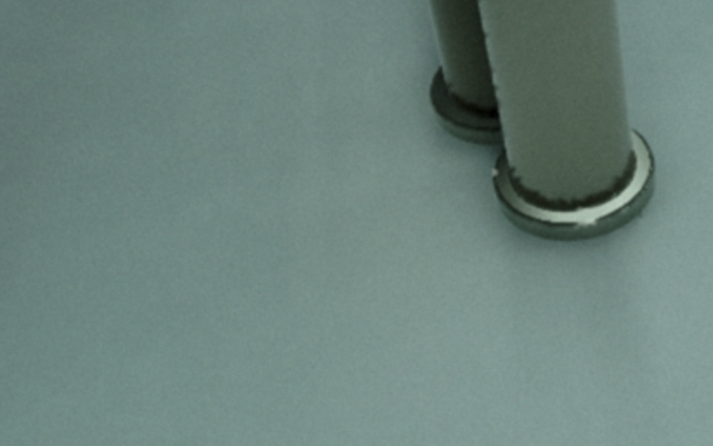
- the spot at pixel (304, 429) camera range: 21 cm
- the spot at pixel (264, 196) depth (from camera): 25 cm
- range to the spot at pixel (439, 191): 24 cm
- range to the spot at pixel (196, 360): 22 cm
